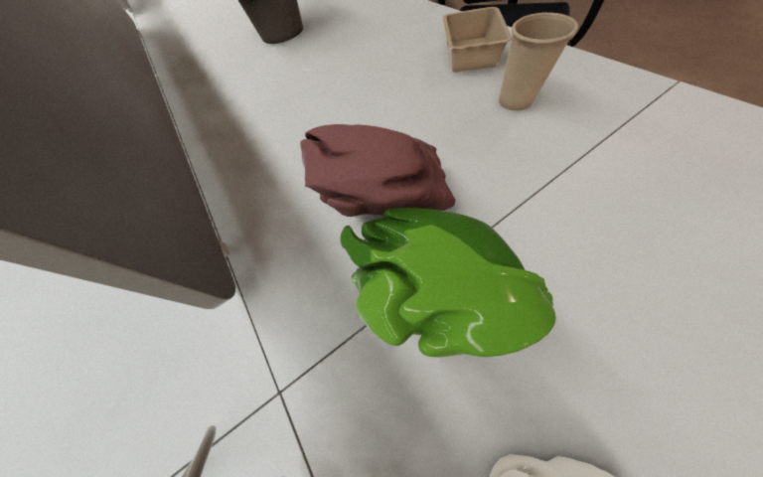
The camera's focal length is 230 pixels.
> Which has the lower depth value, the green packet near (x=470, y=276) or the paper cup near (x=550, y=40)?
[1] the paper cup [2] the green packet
2
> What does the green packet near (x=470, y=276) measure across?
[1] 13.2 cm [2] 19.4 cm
1
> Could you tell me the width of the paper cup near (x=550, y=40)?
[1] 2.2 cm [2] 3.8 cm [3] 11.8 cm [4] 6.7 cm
4
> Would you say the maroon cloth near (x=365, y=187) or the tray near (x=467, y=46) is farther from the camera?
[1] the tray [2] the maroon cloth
1
